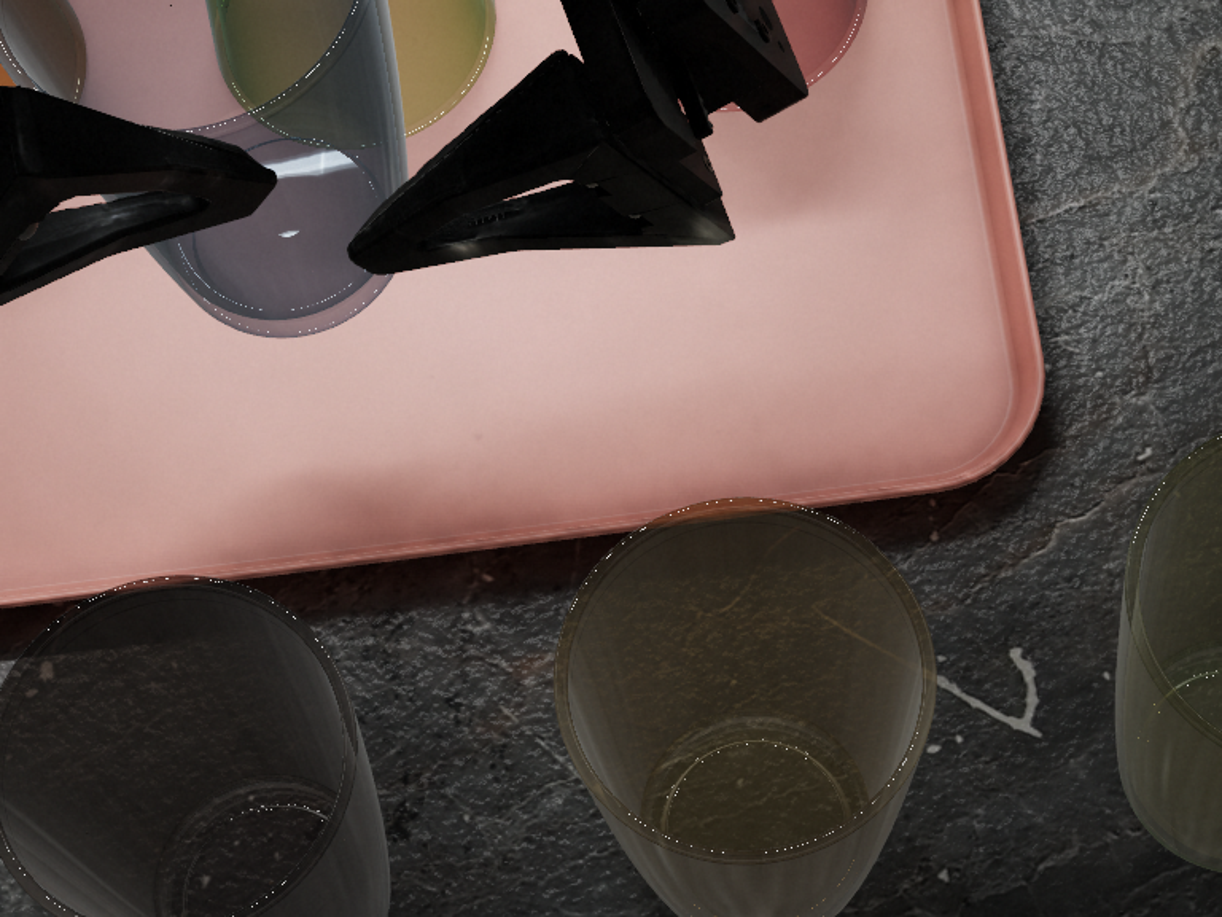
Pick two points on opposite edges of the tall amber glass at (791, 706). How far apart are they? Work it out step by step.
Actual span ≈ 8.3 cm
Endpoints: (555, 706), (934, 706)
Span in pixels = 934 − 555 = 379 px
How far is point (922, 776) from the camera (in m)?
0.763
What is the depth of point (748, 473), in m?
0.795
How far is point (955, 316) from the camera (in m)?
0.808
